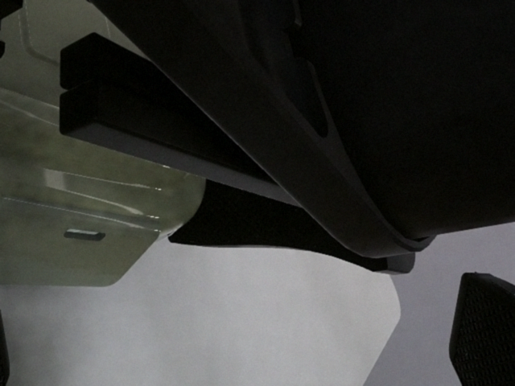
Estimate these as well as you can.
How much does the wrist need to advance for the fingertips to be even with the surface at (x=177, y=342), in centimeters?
about 7.2 centimeters
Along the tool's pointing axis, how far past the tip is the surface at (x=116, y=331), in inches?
about 2.2 inches
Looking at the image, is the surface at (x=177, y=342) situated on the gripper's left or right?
left
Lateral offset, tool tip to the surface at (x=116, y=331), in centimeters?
left: 4.1 centimeters
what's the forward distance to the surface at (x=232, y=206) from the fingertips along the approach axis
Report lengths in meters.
about 0.047 meters
